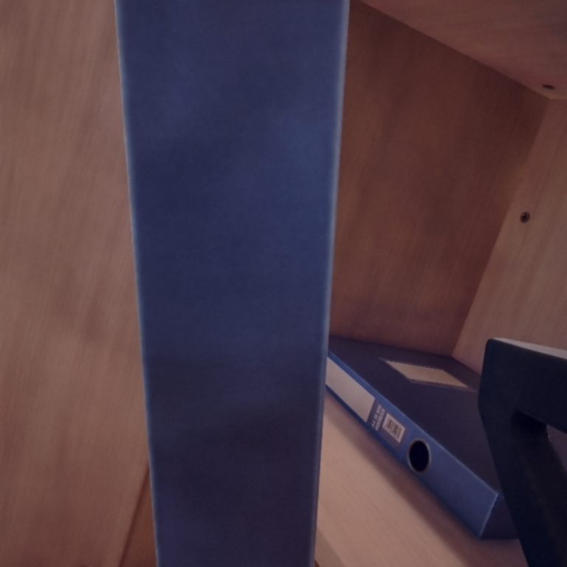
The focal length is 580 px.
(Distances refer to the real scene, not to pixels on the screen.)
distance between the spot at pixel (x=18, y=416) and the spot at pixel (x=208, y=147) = 60.0 cm
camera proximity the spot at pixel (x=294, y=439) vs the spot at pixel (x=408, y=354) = the spot at pixel (x=294, y=439)
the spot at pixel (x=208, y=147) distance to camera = 9.2 cm
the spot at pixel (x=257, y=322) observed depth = 10.4 cm
